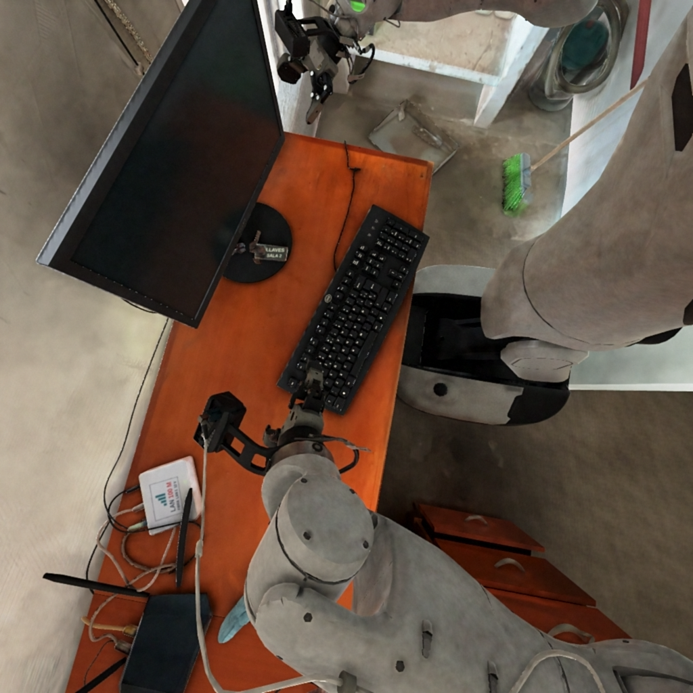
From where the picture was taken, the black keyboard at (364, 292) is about 0.60 m away.
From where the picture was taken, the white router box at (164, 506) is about 0.52 m away.
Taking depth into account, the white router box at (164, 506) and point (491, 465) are 1.33 m apart.
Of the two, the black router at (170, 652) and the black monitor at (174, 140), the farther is the black router.
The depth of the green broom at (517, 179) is 1.43 m.
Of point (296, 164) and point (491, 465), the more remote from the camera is point (491, 465).
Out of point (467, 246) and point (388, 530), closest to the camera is point (388, 530).
